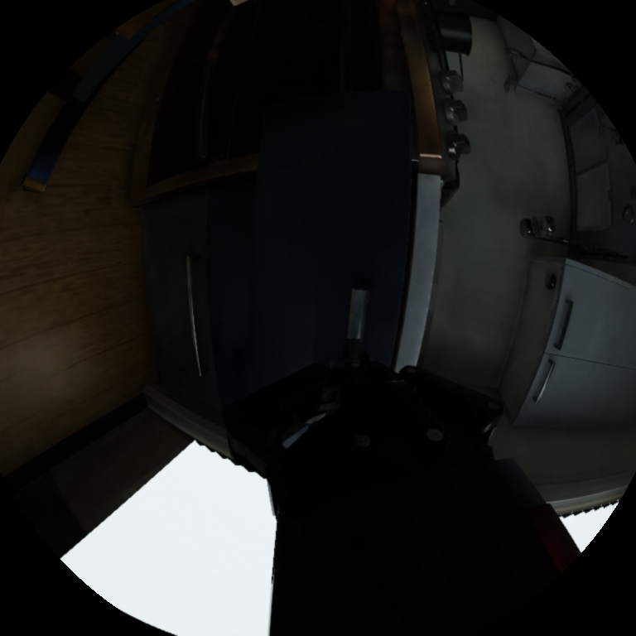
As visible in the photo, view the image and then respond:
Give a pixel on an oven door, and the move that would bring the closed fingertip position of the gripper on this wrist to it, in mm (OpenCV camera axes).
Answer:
(195, 74), offset (-361, -691, 193)

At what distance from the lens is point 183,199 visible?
1.769 ft

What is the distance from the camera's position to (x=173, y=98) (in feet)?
1.328

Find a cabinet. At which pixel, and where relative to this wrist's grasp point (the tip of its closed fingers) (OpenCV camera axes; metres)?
(589,310), offset (0.895, -0.047, 0.280)

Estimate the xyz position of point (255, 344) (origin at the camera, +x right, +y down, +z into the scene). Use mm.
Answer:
(-71, 30, 271)

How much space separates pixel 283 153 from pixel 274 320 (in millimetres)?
173

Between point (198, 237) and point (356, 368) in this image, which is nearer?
point (356, 368)

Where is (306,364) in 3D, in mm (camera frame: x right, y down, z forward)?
(-12, 49, 253)

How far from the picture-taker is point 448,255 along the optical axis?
2.931 feet

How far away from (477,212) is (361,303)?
3.224ft

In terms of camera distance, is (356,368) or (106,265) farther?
(106,265)

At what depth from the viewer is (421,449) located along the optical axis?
0.067 metres

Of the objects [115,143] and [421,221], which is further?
[115,143]

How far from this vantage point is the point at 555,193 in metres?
0.608

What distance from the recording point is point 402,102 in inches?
5.85

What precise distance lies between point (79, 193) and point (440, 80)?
930mm

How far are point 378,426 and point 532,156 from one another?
1.310 m

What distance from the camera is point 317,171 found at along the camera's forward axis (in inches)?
7.69

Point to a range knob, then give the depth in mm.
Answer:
(457, 114), 245 mm

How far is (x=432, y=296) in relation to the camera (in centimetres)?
92.7
